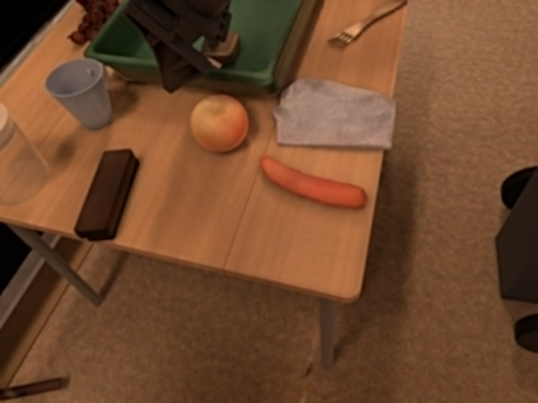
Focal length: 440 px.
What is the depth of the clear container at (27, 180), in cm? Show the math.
Actual size ~ 8.3 cm
Edge pixels: (24, 133), (24, 202)
Size in the image = 202 - 133 = 69 px
Depth = focal length * actual size / size in the image = 440 * 8.3 / 69 = 52.9 cm
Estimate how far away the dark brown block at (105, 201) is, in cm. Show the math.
Actual size ~ 12.2 cm
Edge pixels: (91, 241), (124, 148)
Size in the image = sqrt((124 - 91)**2 + (241 - 148)**2) = 99 px
Depth = focal length * actual size / size in the image = 440 * 12.2 / 99 = 54.2 cm
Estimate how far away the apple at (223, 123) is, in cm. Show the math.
Actual size ~ 6.8 cm
Edge pixels: (190, 123), (247, 123)
Size in the image = 247 - 190 = 57 px
Depth = focal length * actual size / size in the image = 440 * 6.8 / 57 = 52.5 cm
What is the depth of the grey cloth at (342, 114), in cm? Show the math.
Actual size ~ 15.6 cm
Edge pixels: (272, 110), (394, 118)
Size in the image = sqrt((394 - 272)**2 + (118 - 110)**2) = 122 px
Depth = focal length * actual size / size in the image = 440 * 15.6 / 122 = 56.3 cm
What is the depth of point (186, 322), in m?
0.912
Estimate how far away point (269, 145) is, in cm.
56.1
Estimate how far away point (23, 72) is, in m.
0.708
